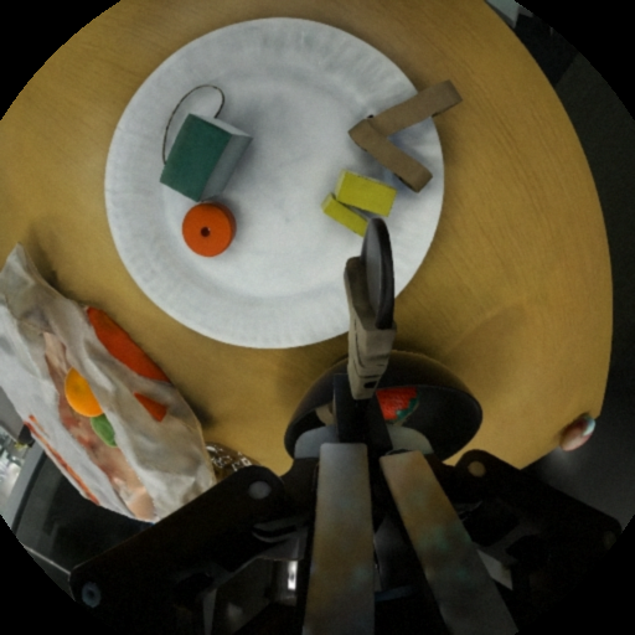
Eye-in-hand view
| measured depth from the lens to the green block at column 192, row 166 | 10.1 centimetres. |
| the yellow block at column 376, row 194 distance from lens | 11.2 centimetres. |
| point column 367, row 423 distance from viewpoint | 6.9 centimetres. |
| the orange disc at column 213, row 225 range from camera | 14.4 centimetres. |
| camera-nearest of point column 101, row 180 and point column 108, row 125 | Point column 108, row 125. |
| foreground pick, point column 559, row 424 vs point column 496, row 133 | Point column 496, row 133. |
